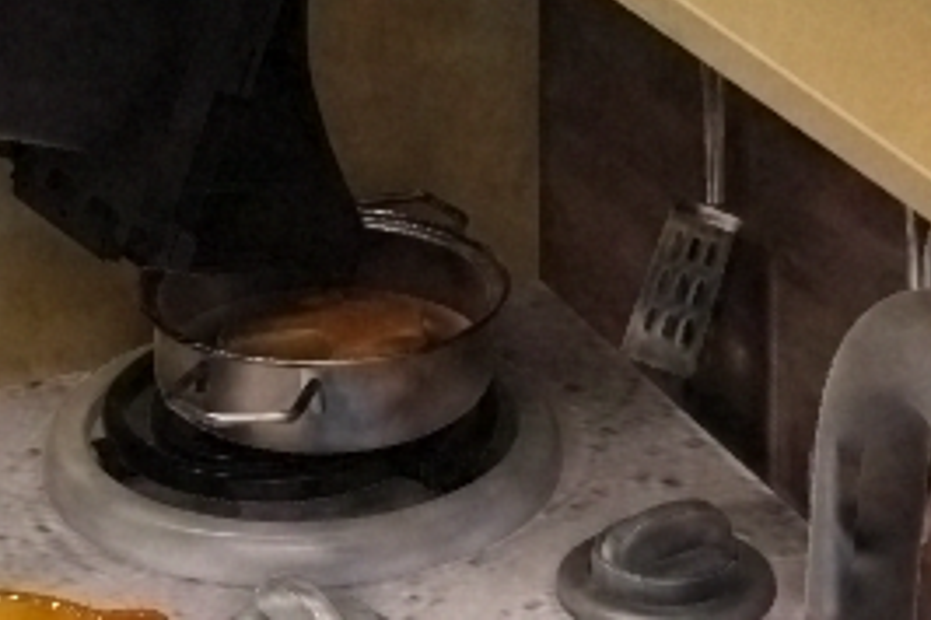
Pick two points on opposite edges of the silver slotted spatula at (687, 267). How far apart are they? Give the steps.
Real size ~ 4.3 cm
Edges: (655, 367), (708, 207)
Size in the image = sqrt((708 - 655)**2 + (367 - 207)**2) = 169 px
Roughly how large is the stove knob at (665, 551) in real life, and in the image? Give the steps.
Real size ~ 3.6 cm
Edges: (592, 551), (741, 551)
Size in the image = 741 - 592 = 149 px
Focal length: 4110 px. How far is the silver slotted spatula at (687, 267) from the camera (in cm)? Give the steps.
Depth = focal length * real size / size in the image = 4110 * 4.3 / 169 = 104.6 cm
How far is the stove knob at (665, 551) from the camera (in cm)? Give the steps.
Depth = focal length * real size / size in the image = 4110 * 3.6 / 149 = 99.3 cm
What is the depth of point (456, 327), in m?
1.097
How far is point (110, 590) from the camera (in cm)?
101.1
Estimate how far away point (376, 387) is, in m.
1.028
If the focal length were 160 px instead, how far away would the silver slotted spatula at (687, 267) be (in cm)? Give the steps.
Depth = focal length * real size / size in the image = 160 * 4.3 / 169 = 4.1 cm
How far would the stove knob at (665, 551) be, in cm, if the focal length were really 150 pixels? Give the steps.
Depth = focal length * real size / size in the image = 150 * 3.6 / 149 = 3.6 cm
